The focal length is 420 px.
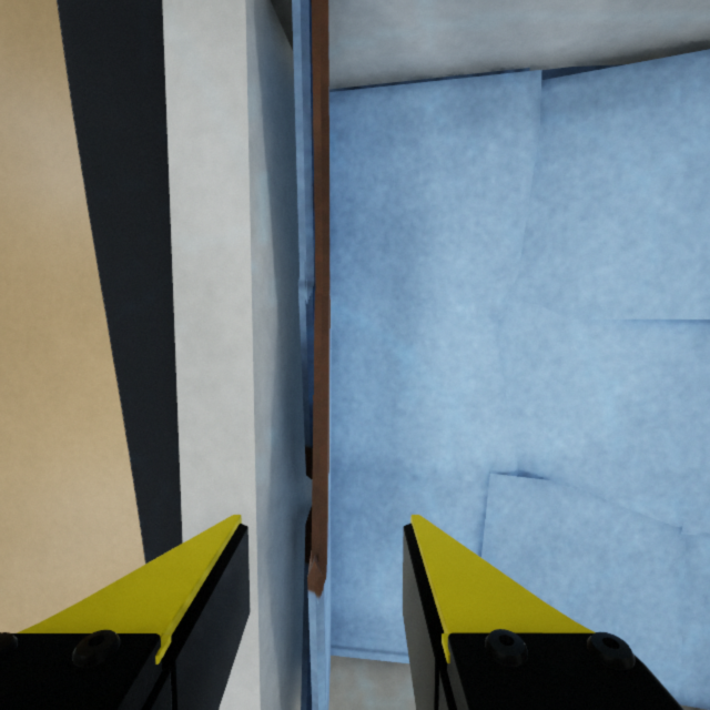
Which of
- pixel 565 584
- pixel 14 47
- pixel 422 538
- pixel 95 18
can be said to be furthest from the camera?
pixel 14 47

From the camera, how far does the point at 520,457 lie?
16.6 centimetres

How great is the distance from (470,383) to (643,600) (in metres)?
0.104

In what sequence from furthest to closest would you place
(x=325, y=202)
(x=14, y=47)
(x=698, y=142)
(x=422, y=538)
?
(x=14, y=47), (x=698, y=142), (x=325, y=202), (x=422, y=538)

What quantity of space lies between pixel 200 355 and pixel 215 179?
0.046m

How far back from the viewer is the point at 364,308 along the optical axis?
0.546 feet

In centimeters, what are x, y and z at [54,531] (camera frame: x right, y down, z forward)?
(-78.0, 46.0, 109.9)

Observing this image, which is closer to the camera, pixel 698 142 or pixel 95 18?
pixel 698 142

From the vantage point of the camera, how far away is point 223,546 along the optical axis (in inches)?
2.74

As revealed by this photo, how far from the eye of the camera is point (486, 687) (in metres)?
0.039

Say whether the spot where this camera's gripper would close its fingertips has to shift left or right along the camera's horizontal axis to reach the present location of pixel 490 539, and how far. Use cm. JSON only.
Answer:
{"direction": "right", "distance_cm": 5.9}

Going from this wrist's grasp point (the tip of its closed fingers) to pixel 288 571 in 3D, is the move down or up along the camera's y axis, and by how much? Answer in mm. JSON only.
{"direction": "down", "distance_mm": 33}

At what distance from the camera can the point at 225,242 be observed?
0.360ft

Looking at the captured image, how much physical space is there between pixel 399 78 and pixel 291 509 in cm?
16.5

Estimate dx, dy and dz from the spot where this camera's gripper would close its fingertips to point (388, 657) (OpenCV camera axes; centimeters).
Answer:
(2.0, 8.7, 9.7)

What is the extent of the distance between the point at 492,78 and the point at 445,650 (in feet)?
0.571

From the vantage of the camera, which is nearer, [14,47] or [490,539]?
[490,539]

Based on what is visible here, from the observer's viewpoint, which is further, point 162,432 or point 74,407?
point 74,407

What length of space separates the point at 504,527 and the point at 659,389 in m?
0.075

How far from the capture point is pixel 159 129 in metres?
0.186

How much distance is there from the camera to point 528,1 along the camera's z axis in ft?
0.399

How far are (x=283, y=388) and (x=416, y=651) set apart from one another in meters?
0.090

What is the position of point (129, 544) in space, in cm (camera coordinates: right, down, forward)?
(-57.3, 48.0, 107.3)

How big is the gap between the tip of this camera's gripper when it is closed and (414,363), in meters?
0.096

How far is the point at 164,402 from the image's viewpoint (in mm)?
197

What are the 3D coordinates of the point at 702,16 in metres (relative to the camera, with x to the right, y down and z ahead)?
(0.105, -0.102, 0.127)

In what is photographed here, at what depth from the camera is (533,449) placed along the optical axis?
0.164m
